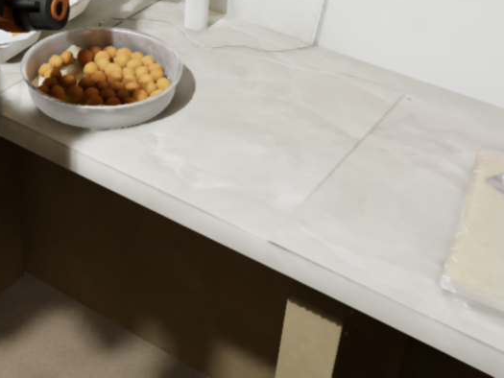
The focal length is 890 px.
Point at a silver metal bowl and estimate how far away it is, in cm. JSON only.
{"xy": [112, 113], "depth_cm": 138.4}
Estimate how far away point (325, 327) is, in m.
1.316
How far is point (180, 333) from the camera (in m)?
2.312
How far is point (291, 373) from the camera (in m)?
1.405
